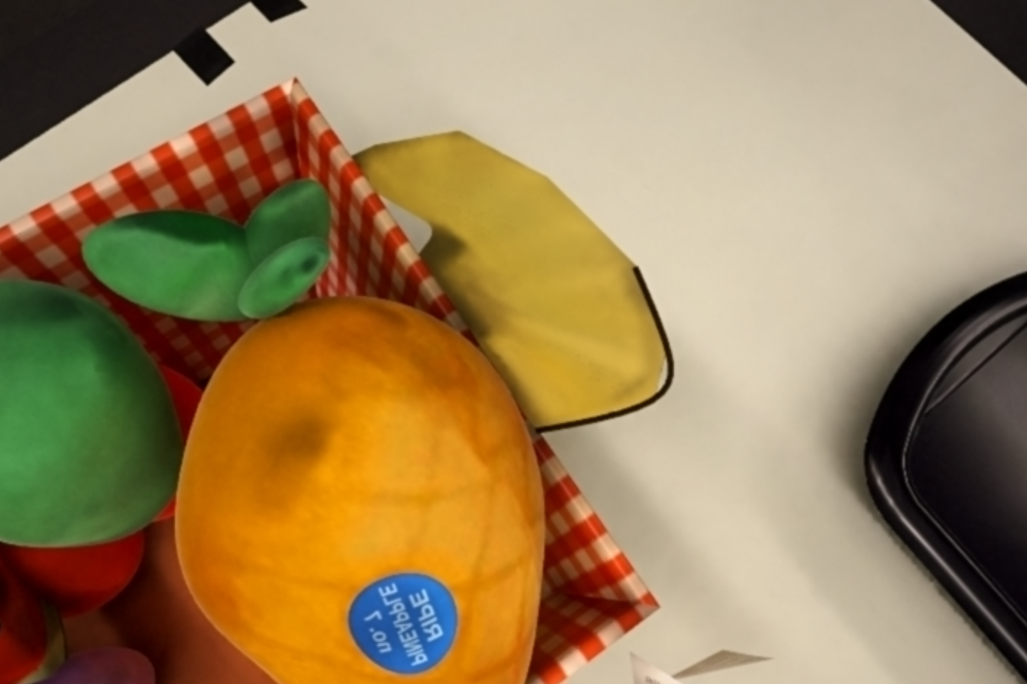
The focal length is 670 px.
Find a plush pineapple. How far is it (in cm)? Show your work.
Location: (391, 430)
Opposite edges: (175, 528), (523, 418)
Apparent size = √((523 − 175)² + (528 − 418)²) = 365 px
Physical size ≈ 7.7 cm
Distance from the camera = focal length × physical size ÷ apparent size = 670 × 7.7 ÷ 365 = 14.1 cm
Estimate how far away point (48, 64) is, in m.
1.150
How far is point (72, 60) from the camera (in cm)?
115.5
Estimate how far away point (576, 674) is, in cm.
25.5
